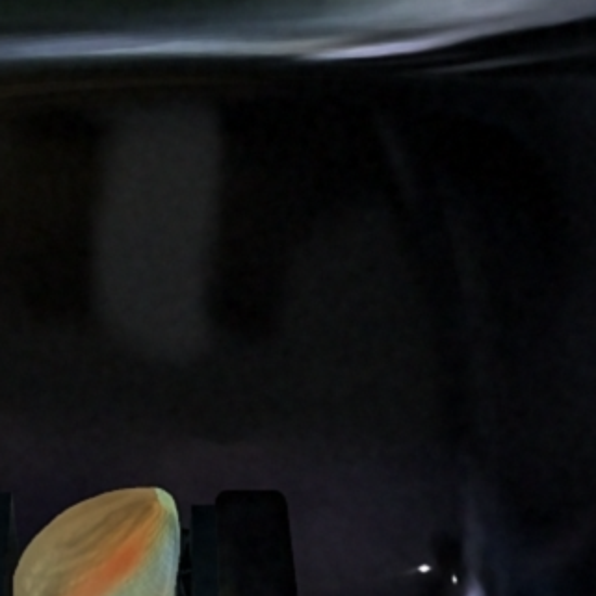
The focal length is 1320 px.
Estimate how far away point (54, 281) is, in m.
0.13
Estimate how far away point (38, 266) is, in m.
0.13
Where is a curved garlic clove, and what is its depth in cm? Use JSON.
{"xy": [90, 557], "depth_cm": 10.6}
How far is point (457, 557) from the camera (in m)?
0.15
